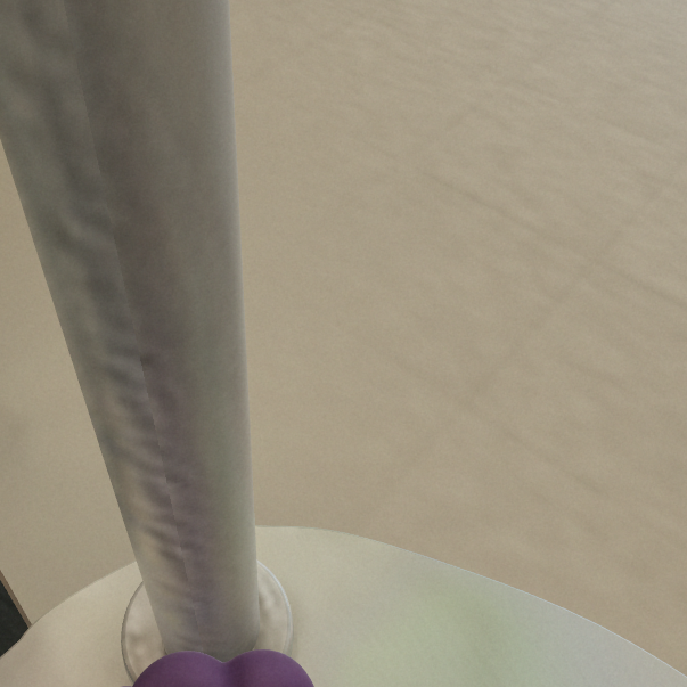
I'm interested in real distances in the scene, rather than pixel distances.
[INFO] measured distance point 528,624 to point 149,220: 0.164 meters
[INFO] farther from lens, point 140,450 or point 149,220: point 140,450
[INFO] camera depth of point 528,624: 0.201 meters
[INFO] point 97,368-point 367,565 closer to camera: point 97,368
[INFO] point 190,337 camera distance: 0.091 meters
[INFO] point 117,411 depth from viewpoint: 0.100 meters
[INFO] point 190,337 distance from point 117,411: 0.017 meters
